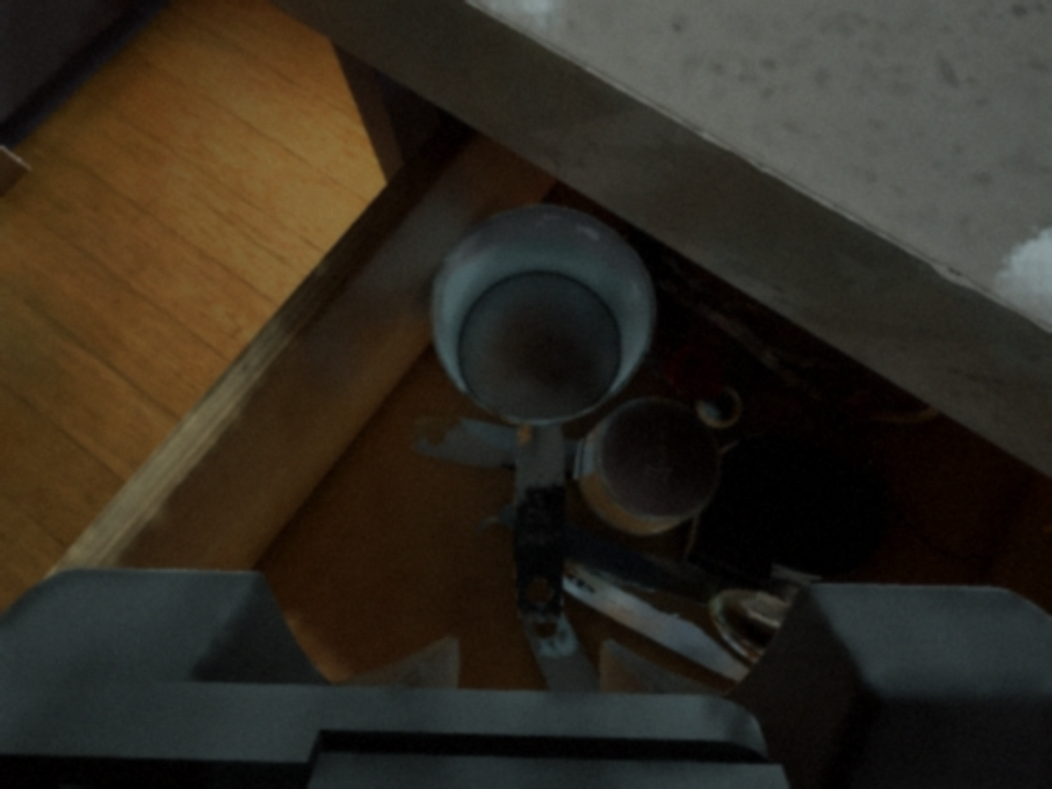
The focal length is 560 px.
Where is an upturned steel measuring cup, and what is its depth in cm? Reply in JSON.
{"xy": [652, 455], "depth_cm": 20.3}
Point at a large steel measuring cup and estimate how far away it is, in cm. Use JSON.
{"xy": [516, 282], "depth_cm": 25.9}
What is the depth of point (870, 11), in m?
0.104
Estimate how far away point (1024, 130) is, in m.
0.097
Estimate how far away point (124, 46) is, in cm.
123.7
